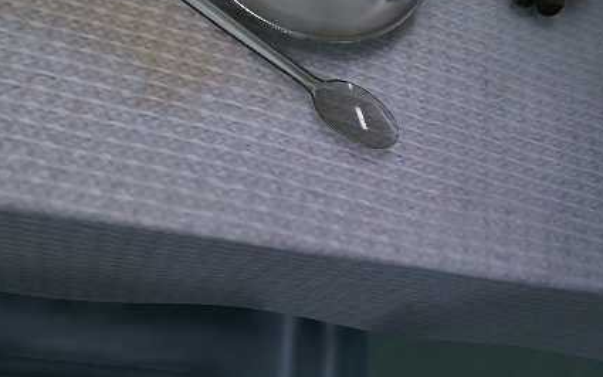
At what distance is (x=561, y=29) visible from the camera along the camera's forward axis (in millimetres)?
359

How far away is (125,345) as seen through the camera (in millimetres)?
558

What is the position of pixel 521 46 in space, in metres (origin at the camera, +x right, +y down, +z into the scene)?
(0.130, -0.084, 0.344)

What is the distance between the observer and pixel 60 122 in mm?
248

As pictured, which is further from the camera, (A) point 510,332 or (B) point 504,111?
(A) point 510,332

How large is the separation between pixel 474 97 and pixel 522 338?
190mm

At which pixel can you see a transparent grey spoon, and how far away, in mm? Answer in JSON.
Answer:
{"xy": [369, 126], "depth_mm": 290}

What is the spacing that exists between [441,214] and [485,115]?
68mm

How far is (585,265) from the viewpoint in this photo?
303 millimetres

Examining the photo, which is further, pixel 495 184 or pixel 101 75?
pixel 495 184

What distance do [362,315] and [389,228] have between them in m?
0.119

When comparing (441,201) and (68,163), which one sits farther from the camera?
(441,201)

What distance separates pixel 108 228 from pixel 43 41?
9.0cm

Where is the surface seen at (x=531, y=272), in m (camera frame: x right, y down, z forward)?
(0.113, 0.041, 0.292)

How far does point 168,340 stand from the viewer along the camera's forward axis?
571 mm

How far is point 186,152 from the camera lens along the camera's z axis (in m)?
0.260

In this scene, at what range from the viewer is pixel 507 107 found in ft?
1.064

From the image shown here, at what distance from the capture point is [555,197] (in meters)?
0.313
